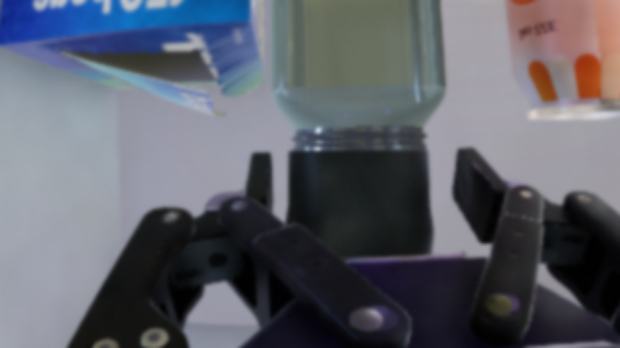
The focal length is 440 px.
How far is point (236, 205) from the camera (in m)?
0.118
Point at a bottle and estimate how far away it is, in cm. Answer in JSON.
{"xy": [327, 29], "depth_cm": 13.2}
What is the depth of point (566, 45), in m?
0.133
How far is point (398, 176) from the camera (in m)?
0.136
